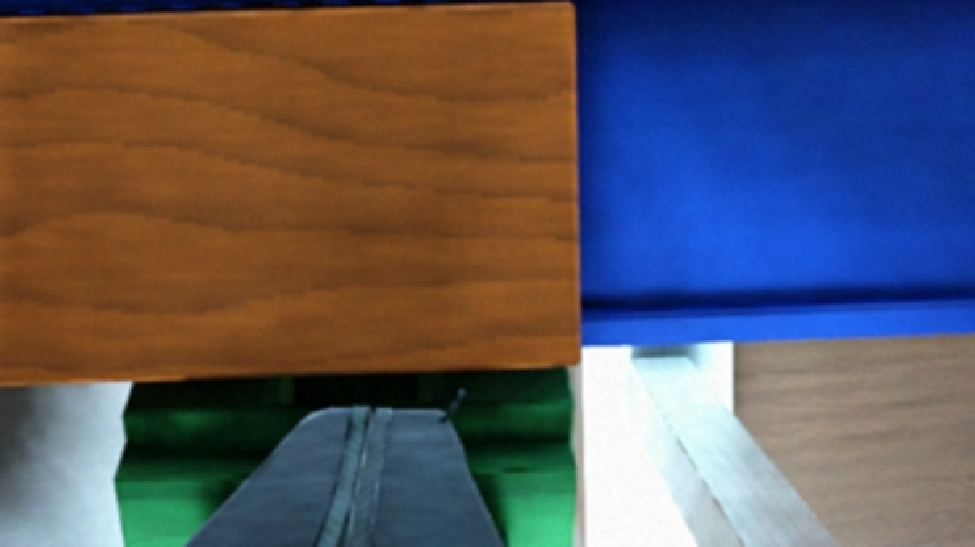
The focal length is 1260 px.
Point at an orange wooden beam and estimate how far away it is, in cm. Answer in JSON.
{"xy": [125, 267], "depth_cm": 8.9}
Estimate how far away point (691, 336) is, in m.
0.109
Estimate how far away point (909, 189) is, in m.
0.110
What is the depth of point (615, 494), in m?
0.254
